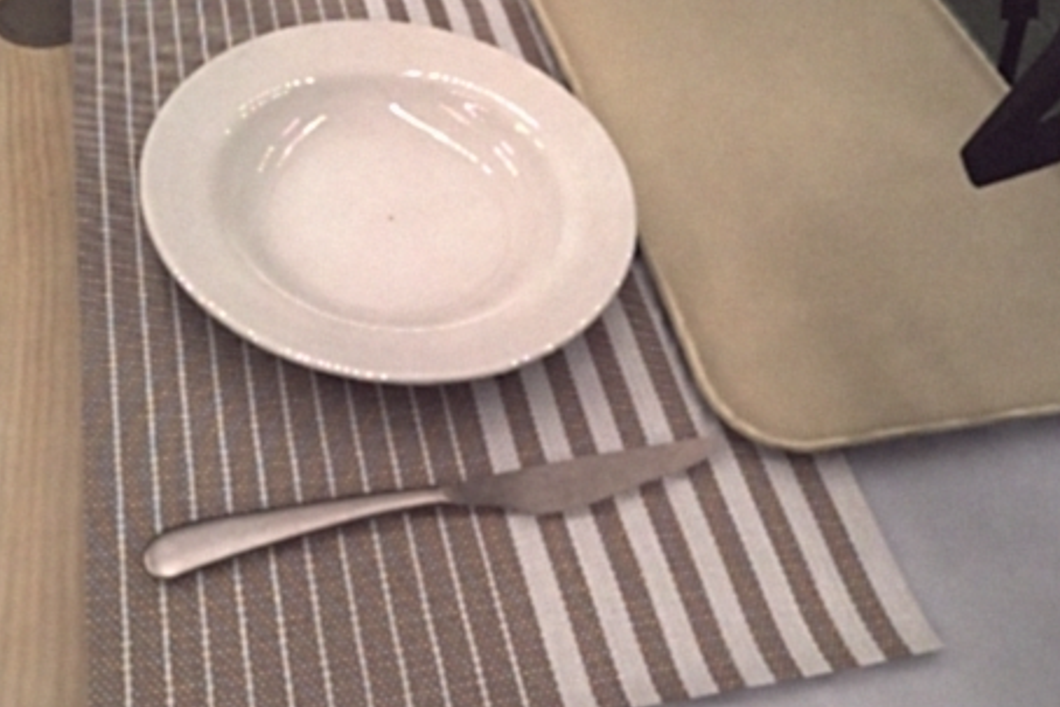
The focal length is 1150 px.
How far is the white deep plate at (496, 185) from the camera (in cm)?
48.4
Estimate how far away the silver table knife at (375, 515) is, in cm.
43.4
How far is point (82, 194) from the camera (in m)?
0.504
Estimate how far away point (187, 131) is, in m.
0.493
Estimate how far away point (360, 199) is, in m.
0.517
